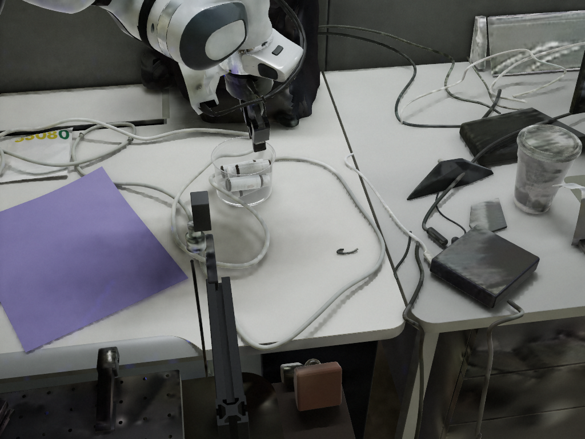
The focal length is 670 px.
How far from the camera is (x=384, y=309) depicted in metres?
1.028

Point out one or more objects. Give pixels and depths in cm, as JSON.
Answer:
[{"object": "purple mat", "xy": [55, 292], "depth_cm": 104.2}, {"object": "white cables", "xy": [149, 138], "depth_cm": 133.2}, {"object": "take away cup", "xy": [539, 174], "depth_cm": 112.4}, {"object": "power strip cord", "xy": [23, 158], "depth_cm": 123.8}]

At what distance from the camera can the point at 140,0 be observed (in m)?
0.891

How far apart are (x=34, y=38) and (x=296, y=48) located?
0.697m

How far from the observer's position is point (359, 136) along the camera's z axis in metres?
1.363

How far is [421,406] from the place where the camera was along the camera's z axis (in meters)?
1.067

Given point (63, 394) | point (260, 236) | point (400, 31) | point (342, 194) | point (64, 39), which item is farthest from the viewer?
point (400, 31)

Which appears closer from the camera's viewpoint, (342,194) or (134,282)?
(134,282)

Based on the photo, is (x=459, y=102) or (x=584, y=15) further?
(x=584, y=15)

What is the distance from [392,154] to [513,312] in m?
0.423

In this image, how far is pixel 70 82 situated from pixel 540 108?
3.355 ft

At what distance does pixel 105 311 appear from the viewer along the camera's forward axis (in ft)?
3.330

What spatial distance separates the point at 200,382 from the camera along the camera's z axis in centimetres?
91.8

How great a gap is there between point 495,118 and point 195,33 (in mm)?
736

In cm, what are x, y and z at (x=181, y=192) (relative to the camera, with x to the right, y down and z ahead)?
(-19.4, -4.7, 117.8)

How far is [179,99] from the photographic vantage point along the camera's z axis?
4.793 ft

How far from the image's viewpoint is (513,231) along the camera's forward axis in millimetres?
1160

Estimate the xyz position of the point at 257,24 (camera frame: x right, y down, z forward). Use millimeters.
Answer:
(-49, -271, 939)
